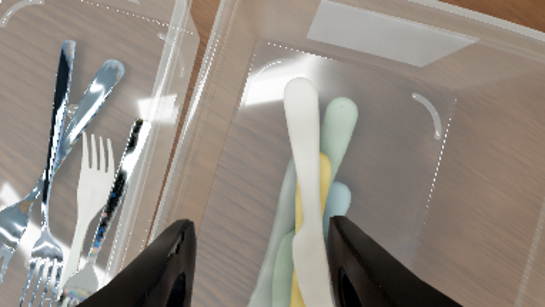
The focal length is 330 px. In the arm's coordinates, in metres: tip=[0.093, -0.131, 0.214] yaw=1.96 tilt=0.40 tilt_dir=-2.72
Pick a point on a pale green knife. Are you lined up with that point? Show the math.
Pale green knife: at (341, 109)
Where the gripper would land: (259, 163)
Gap right in the picture ~ 0.057 m
Gap up in the picture ~ 0.038 m
Picture right, in the arm's axes = (cos(yaw), sin(yaw)) = (cos(1.96), sin(1.96)) = (-0.379, 0.925)
Picture up, in the arm's axes = (-sin(yaw), cos(yaw)) = (-0.925, -0.379)
Move = gap right * picture right + gap up * picture up = 0.057 * (-0.379, 0.925) + 0.038 * (-0.925, -0.379) = (-0.057, 0.038) m
Target = tip + move = (0.093, -0.131) + (-0.057, 0.038) = (0.036, -0.093) m
Distance to move = sqrt((-0.057)**2 + 0.038**2) = 0.069 m
Lined up (within 0.02 m)? 0.069 >= 0.02, so no
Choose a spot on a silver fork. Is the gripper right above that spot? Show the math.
Silver fork: at (4, 229)
Where the gripper would land: (259, 163)
Gap right in the picture ~ -0.180 m
Gap up in the picture ~ -0.040 m
Picture right, in the arm's axes = (cos(yaw), sin(yaw)) = (cos(1.96), sin(1.96)) = (-0.379, 0.925)
Picture up, in the arm's axes = (-sin(yaw), cos(yaw)) = (-0.925, -0.379)
Move = gap right * picture right + gap up * picture up = -0.180 * (-0.379, 0.925) + (-0.040) * (-0.925, -0.379) = (0.105, -0.151) m
Target = tip + move = (0.093, -0.131) + (0.105, -0.151) = (0.198, -0.282) m
Distance to move = sqrt(0.105**2 + (-0.151)**2) = 0.184 m
Lined up (within 0.02 m)? 0.184 >= 0.02, so no
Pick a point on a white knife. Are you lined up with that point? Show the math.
White knife: at (303, 124)
Where the gripper would land: (259, 163)
Gap right in the picture ~ 0.028 m
Gap up in the picture ~ 0.029 m
Picture right, in the arm's axes = (cos(yaw), sin(yaw)) = (cos(1.96), sin(1.96)) = (-0.379, 0.925)
Picture up, in the arm's axes = (-sin(yaw), cos(yaw)) = (-0.925, -0.379)
Move = gap right * picture right + gap up * picture up = 0.028 * (-0.379, 0.925) + 0.029 * (-0.925, -0.379) = (-0.037, 0.015) m
Target = tip + move = (0.093, -0.131) + (-0.037, 0.015) = (0.056, -0.116) m
Distance to move = sqrt((-0.037)**2 + 0.015**2) = 0.040 m
Lined up (within 0.02 m)? 0.040 >= 0.02, so no
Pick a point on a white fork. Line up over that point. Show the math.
White fork: at (92, 197)
Where the gripper would land: (259, 163)
Gap right in the picture ~ -0.125 m
Gap up in the picture ~ -0.022 m
Picture right, in the arm's axes = (cos(yaw), sin(yaw)) = (cos(1.96), sin(1.96)) = (-0.379, 0.925)
Picture up, in the arm's axes = (-sin(yaw), cos(yaw)) = (-0.925, -0.379)
Move = gap right * picture right + gap up * picture up = -0.125 * (-0.379, 0.925) + (-0.022) * (-0.925, -0.379) = (0.068, -0.107) m
Target = tip + move = (0.093, -0.131) + (0.068, -0.107) = (0.161, -0.238) m
Distance to move = sqrt(0.068**2 + (-0.107)**2) = 0.127 m
Already lined up (within 0.02 m)? 0.127 >= 0.02, so no
